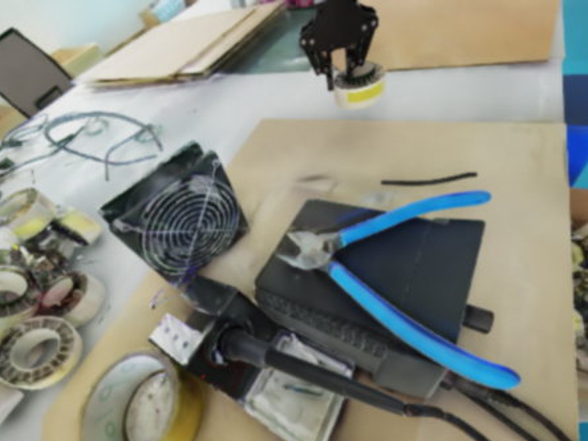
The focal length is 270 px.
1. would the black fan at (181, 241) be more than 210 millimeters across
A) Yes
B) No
B
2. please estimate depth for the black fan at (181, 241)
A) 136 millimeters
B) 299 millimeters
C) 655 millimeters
B
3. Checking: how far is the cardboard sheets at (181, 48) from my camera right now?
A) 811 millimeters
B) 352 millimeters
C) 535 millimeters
A
